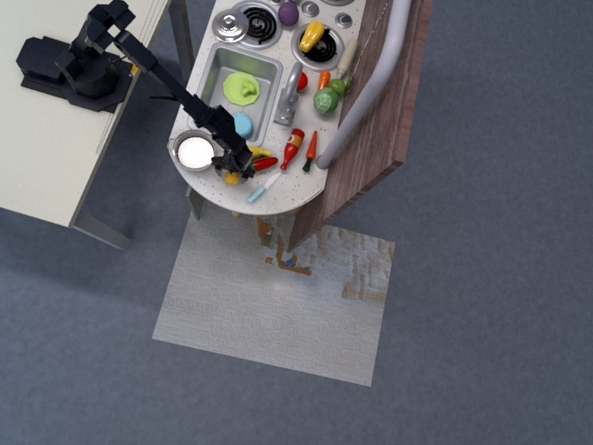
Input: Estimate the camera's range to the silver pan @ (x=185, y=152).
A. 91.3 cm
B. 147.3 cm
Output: A
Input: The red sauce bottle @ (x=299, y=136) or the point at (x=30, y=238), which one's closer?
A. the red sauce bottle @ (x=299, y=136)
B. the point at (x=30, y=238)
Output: A
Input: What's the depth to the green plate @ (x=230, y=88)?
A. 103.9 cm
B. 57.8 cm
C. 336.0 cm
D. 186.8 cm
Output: A
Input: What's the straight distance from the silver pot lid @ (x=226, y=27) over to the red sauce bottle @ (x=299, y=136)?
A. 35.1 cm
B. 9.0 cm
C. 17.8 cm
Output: A
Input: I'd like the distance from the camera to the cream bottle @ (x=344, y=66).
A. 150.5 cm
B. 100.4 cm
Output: B
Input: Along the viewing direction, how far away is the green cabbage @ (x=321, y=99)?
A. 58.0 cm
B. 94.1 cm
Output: B
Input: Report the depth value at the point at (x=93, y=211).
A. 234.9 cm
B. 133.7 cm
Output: B
